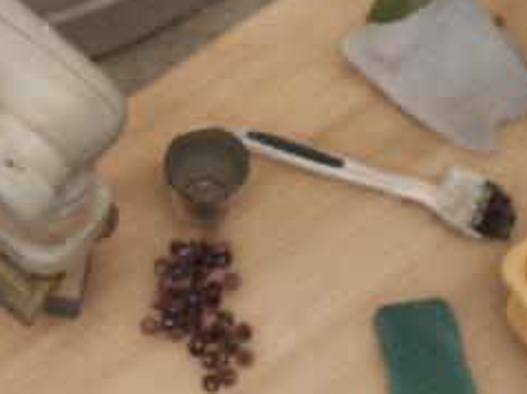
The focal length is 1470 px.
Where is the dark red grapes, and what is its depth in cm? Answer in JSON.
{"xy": [195, 252], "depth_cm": 132.9}
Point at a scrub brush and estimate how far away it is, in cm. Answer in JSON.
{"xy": [464, 203], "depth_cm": 134.4}
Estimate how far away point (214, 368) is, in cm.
132.0
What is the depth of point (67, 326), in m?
1.324
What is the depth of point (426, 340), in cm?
131.3
